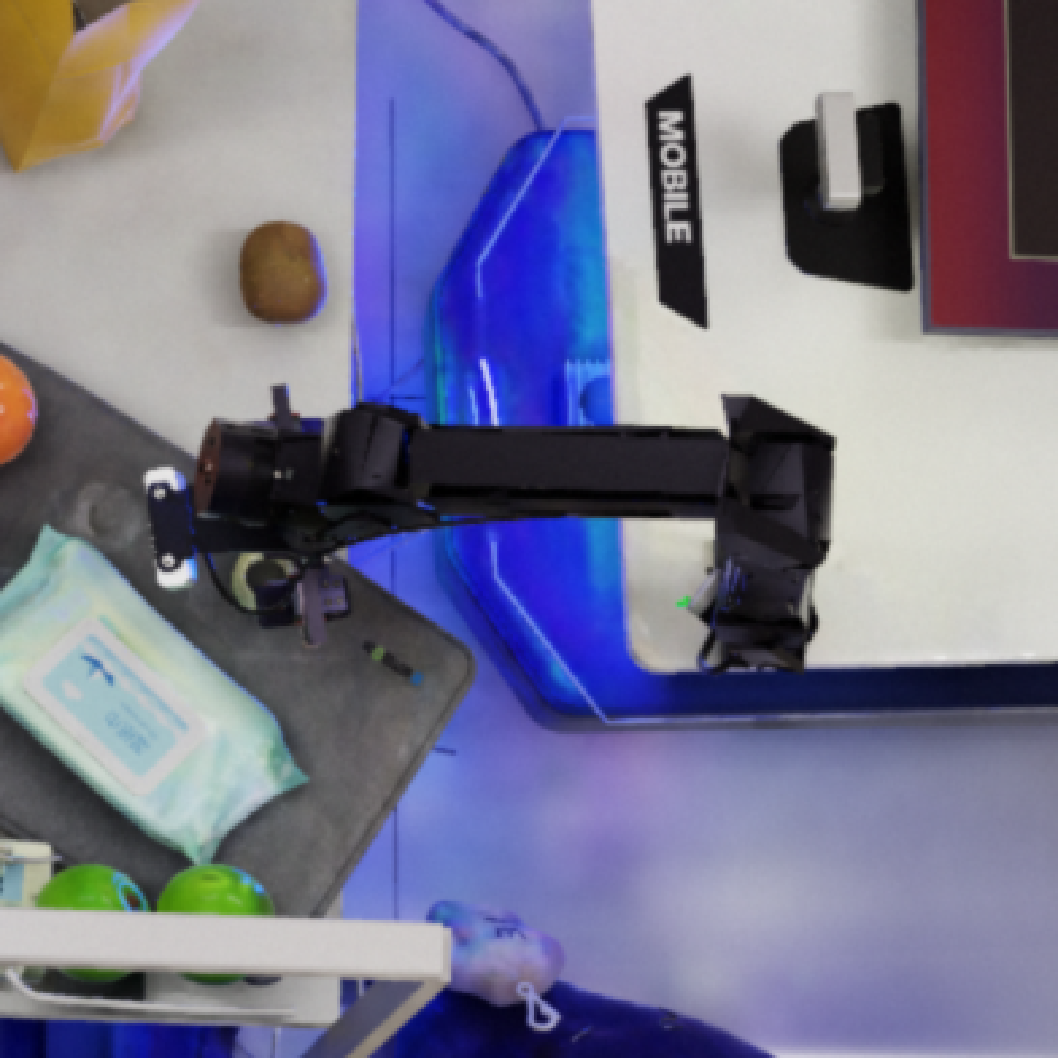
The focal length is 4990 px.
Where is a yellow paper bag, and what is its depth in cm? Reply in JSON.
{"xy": [68, 93], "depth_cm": 325.8}
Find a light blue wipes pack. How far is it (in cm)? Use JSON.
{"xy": [209, 757], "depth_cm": 328.2}
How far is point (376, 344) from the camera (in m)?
4.197
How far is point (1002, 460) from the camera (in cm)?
343.6
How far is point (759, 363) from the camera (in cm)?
343.5
